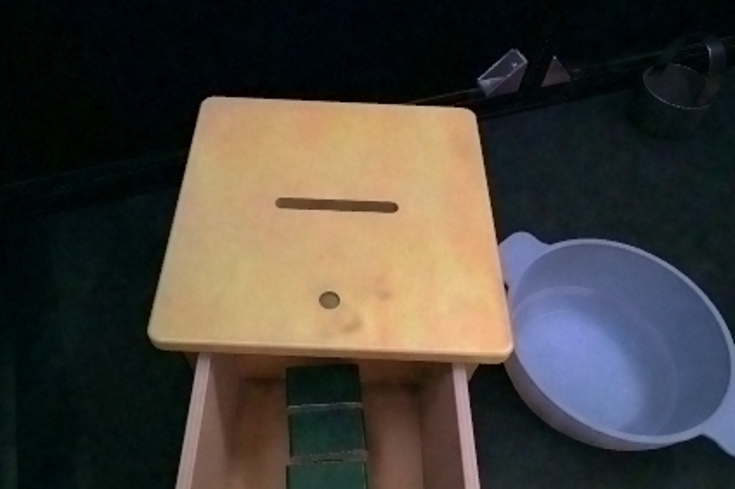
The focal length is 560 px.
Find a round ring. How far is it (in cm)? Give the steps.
Pixel: (659, 117)
Endpoints: (653, 65), (708, 107)
Apparent span = sqrt((708 - 653)^2 + (107 - 65)^2) = 69 px
Physical span: about 5.8 cm
Depth = focal length * physical span / apparent span = 560 * 5.8 / 69 = 47.1 cm
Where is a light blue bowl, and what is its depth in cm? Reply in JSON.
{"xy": [617, 356], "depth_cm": 34.5}
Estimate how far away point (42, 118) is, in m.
0.360
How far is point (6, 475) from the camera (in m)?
0.298
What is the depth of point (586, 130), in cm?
46.2
